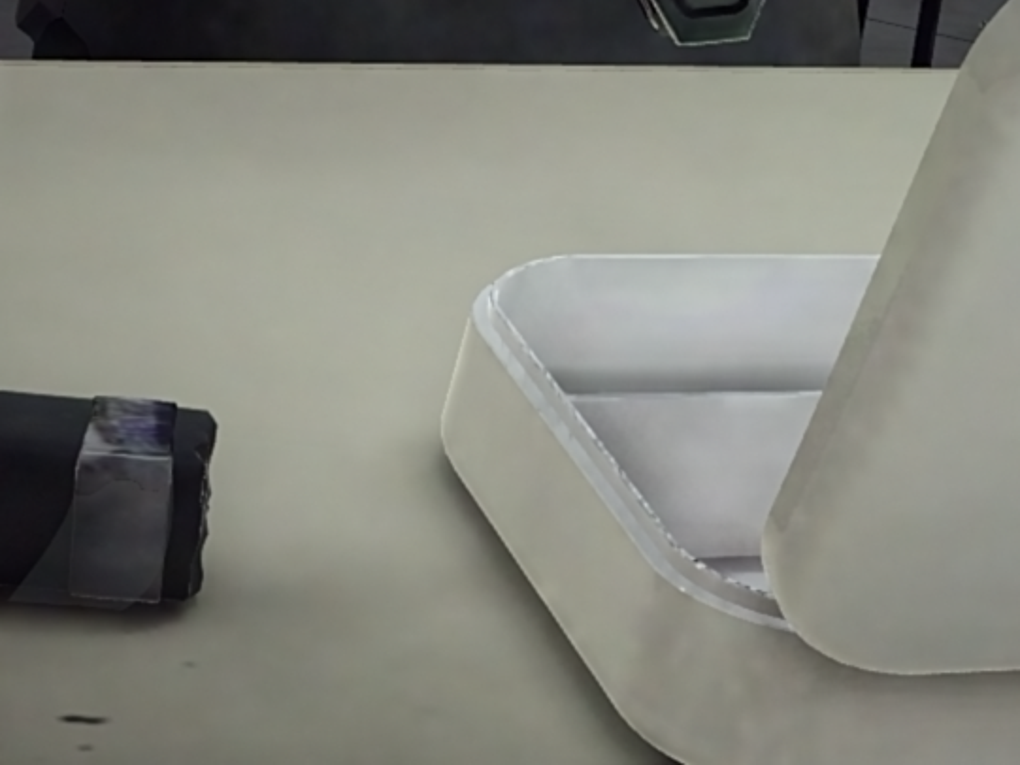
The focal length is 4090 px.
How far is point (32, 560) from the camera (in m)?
0.387
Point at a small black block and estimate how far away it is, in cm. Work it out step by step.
Location: (98, 460)
Edge pixels: (98, 608), (110, 396)
Apparent size = sqrt((110 - 98)^2 + (608 - 396)^2) = 212 px
Actual size ≈ 2.1 cm
Depth = focal length * actual size / apparent size = 4090 * 2.1 / 212 = 40.5 cm
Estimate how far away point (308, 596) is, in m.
0.399
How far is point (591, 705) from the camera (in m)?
0.387
